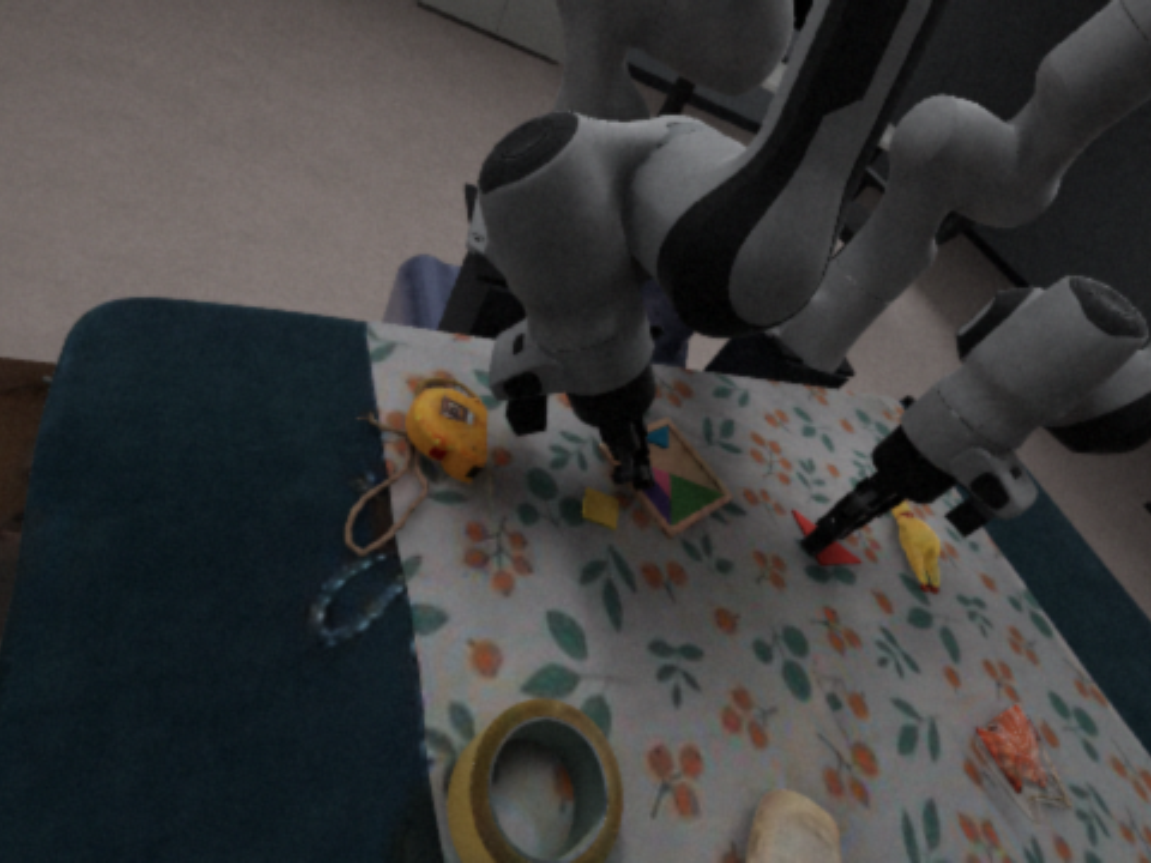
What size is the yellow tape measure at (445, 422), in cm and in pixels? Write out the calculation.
Real size ≈ 7.7 cm
Endpoints: (415, 398), (486, 455)
Apparent size = √((486 - 415)² + (455 - 398)²) = 91 px
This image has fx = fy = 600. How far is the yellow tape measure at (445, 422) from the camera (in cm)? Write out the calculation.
Depth = focal length · real size / apparent size = 600 · 7.7 / 91 = 50.8 cm
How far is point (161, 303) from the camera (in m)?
0.506
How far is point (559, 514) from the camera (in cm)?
55.3
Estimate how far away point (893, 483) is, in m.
0.584
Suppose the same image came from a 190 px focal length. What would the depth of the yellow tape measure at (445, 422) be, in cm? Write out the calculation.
Depth = focal length · real size / apparent size = 190 · 7.7 / 91 = 16.1 cm
